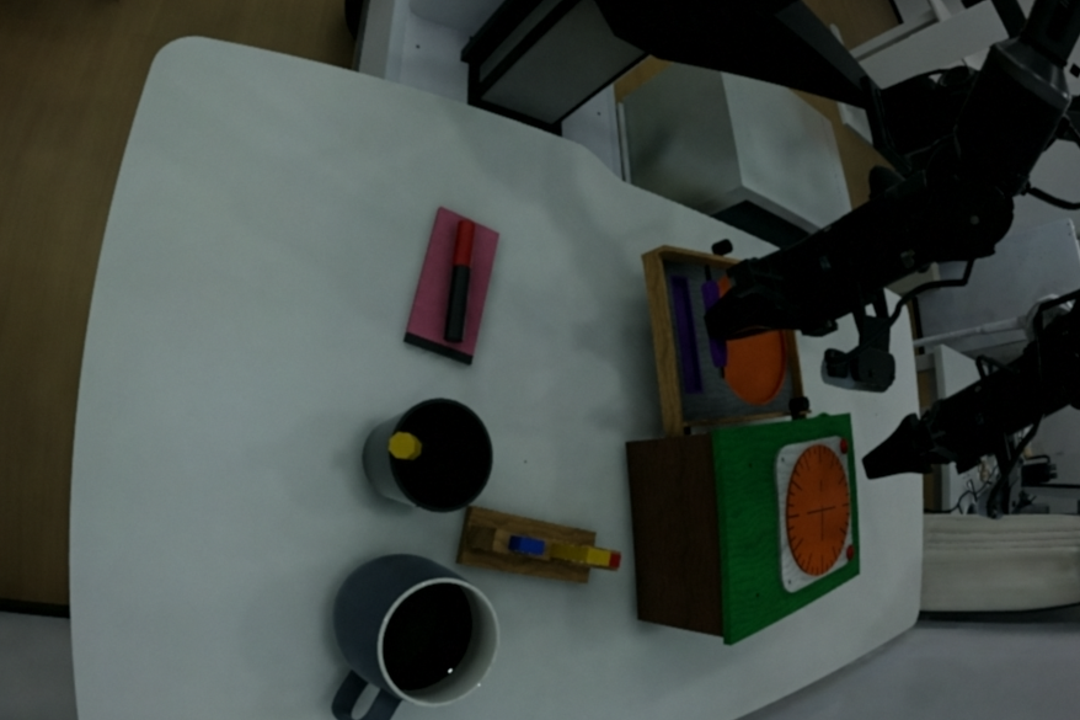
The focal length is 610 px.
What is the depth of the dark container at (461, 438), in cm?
37.2
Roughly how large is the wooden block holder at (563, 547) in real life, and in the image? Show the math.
Physical span ≈ 12.0 cm
Opposite edges: (461, 533), (619, 565)
Span in pixels = √((619 - 461)² + (565 - 533)²) = 161 px
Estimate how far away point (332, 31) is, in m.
1.283
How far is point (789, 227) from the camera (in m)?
1.543
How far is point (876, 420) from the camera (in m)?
0.799
